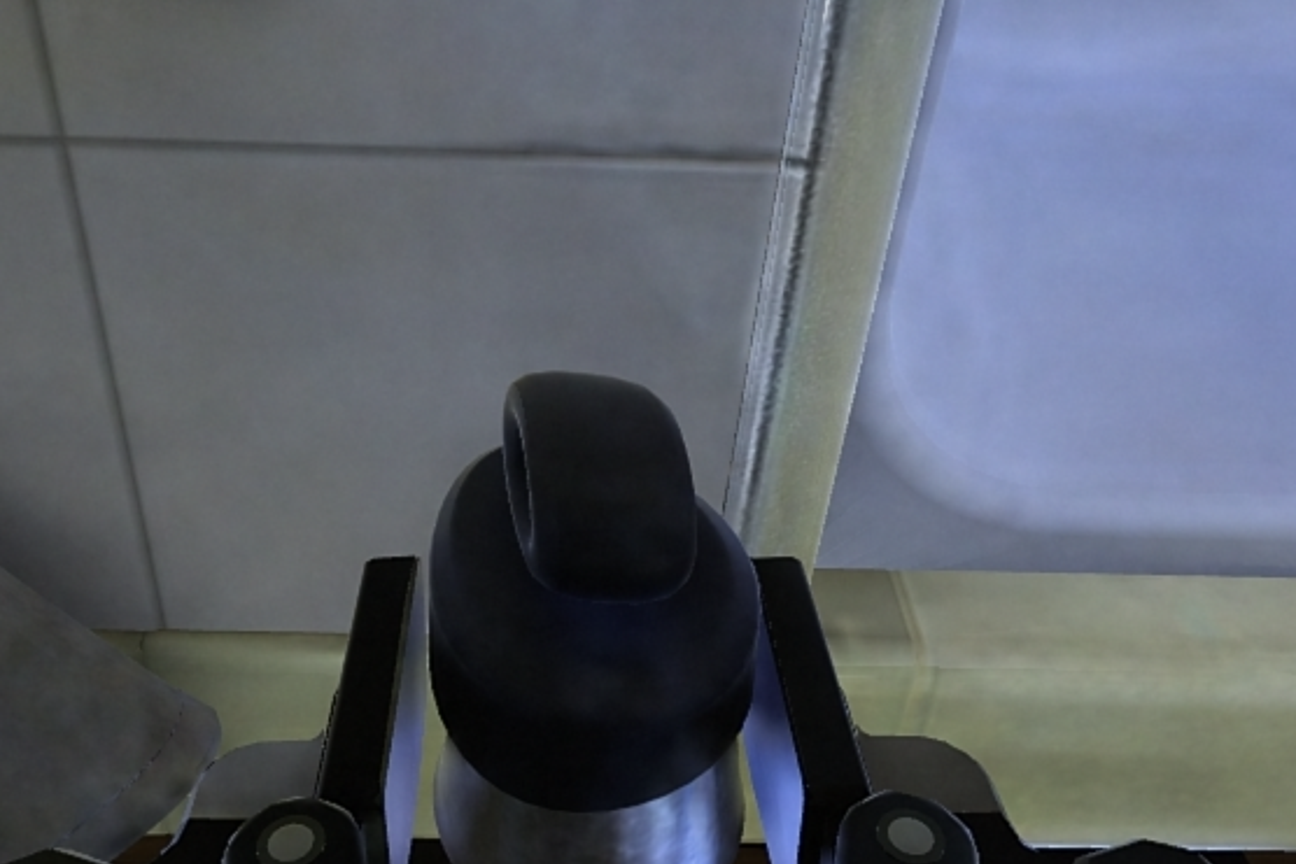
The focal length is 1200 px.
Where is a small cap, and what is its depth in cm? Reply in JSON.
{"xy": [651, 662], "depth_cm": 12.1}
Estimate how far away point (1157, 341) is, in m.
0.29
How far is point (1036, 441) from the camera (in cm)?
26.4
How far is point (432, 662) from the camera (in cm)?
13.7
